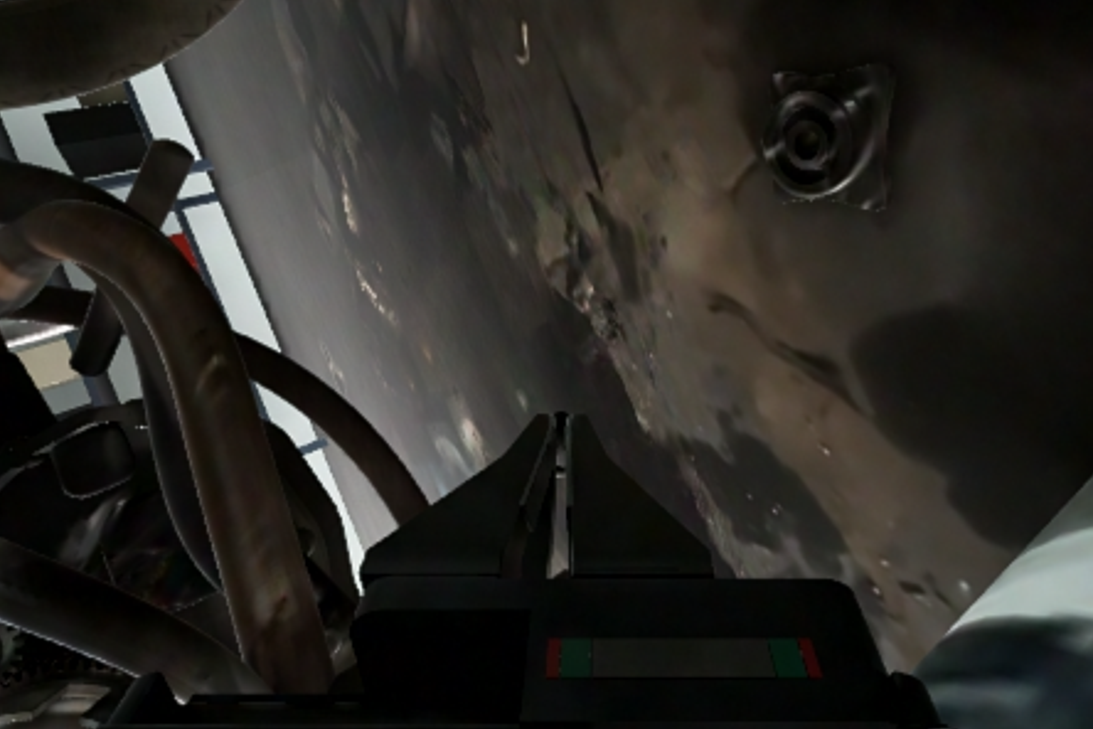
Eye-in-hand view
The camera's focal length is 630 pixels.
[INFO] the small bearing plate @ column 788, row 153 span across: 4.7 cm
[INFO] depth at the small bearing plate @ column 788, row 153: 25.8 cm
